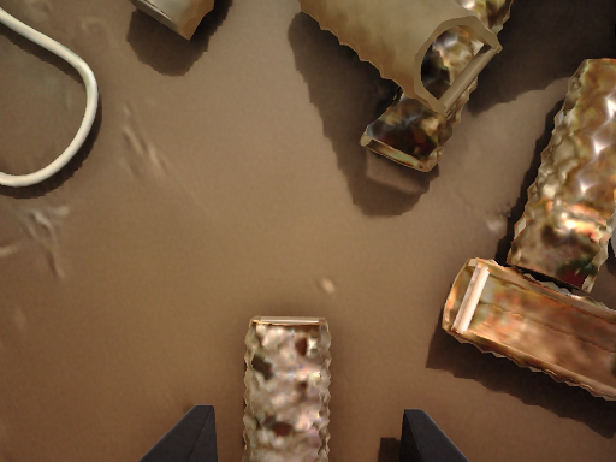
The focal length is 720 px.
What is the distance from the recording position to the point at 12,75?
12.7 centimetres

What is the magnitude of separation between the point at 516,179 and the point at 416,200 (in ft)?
0.06

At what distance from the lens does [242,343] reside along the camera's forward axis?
0.13 meters

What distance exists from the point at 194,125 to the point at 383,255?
40 mm

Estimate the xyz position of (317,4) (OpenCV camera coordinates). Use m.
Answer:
(0.001, -0.035, 0.111)

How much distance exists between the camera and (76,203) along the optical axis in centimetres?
12.7

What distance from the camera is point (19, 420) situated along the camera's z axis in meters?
0.13

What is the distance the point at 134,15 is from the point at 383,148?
50 mm

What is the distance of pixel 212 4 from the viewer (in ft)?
0.40

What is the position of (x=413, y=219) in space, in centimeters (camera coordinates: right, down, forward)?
(1.8, -0.2, 12.7)

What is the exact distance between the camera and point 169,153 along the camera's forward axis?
0.13 metres

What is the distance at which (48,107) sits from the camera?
0.13 meters

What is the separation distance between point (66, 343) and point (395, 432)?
0.06 metres

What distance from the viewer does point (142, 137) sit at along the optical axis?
0.417ft
